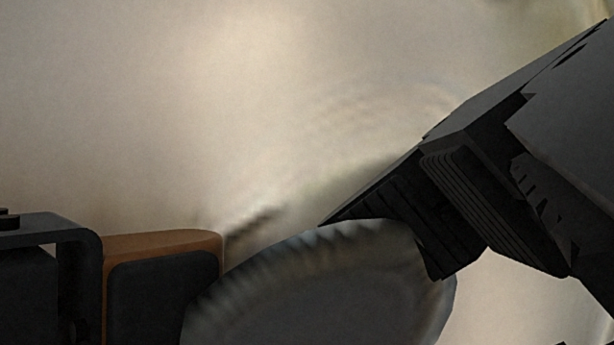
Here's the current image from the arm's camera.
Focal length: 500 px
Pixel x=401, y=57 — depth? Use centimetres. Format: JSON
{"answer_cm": 12.8}
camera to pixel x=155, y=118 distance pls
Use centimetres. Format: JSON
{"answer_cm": 11.0}
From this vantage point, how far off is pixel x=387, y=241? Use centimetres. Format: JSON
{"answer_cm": 9.8}
